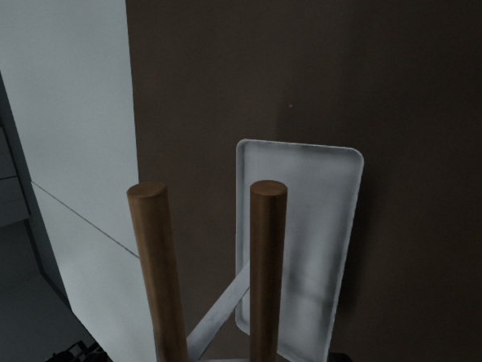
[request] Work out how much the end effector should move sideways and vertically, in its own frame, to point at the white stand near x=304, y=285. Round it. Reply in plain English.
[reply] To line the gripper up with the white stand near x=304, y=285 in its own frame, it should move 3 inches right and 1 inch down.
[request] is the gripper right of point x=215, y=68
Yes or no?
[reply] yes
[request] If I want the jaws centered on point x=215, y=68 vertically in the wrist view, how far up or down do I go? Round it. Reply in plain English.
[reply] In the end effector frame, the vertical misalignment between the approach axis and point x=215, y=68 is 9 inches up.
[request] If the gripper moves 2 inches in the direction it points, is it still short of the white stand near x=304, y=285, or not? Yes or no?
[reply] yes
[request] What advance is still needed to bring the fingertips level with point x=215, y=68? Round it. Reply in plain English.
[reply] For the fingertips to be even with point x=215, y=68, the arm must advance 6 inches.
